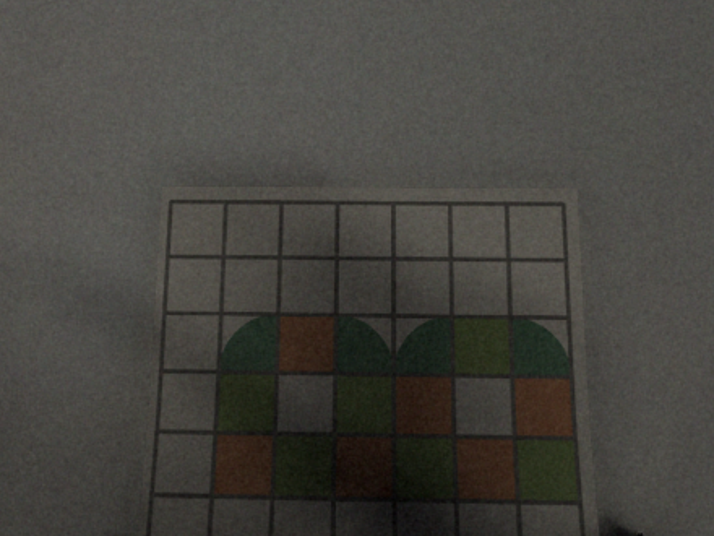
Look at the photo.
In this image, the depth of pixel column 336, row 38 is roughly 4.9 inches.
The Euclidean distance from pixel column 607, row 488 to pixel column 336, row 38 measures 4.3 inches.
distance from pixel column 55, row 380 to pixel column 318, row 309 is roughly 2.2 inches
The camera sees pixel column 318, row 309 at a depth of 4.4 inches.
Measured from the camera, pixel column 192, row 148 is 4.7 inches away.
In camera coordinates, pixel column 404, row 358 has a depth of 4.3 inches.
